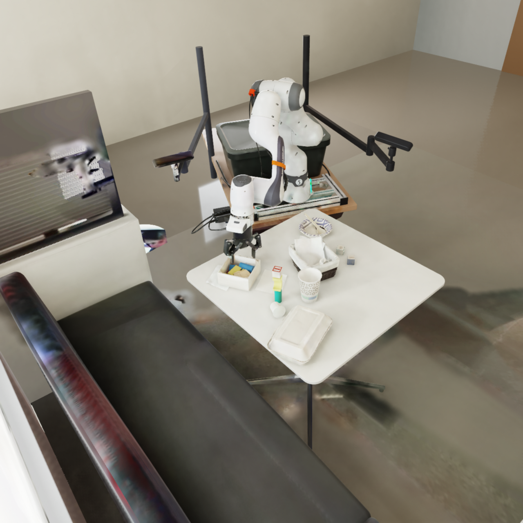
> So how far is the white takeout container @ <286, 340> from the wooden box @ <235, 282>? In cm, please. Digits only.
40
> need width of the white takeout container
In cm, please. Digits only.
15
